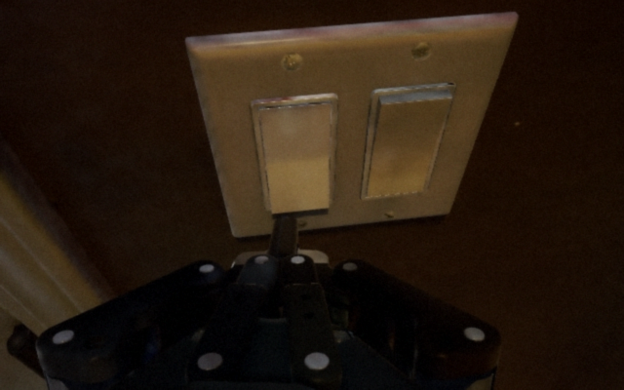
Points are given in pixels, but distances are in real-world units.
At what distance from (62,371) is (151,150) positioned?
0.098 metres

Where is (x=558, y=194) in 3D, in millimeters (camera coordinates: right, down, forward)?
(135, 0, 258)

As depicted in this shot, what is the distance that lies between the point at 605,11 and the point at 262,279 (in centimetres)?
15.7

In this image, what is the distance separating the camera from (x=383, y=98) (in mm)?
179

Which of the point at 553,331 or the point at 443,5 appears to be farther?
the point at 553,331

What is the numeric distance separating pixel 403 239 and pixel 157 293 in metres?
0.163

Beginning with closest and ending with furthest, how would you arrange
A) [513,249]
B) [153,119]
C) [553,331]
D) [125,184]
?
[153,119], [125,184], [513,249], [553,331]

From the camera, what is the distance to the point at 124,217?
0.226m

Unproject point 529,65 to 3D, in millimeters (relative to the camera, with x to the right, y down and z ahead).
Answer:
(87, -51, 187)

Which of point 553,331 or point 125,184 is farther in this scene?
point 553,331

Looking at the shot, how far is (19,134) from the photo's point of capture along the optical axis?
0.180 m

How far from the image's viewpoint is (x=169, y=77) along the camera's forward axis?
0.169m

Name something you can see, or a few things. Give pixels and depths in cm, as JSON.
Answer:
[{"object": "light switch rocker", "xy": [303, 128], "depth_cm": 18.5}]

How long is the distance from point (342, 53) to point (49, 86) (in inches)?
4.09

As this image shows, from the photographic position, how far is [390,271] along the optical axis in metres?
0.301

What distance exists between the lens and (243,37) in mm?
158

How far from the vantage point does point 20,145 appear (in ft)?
0.605

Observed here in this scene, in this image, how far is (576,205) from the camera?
0.269 m
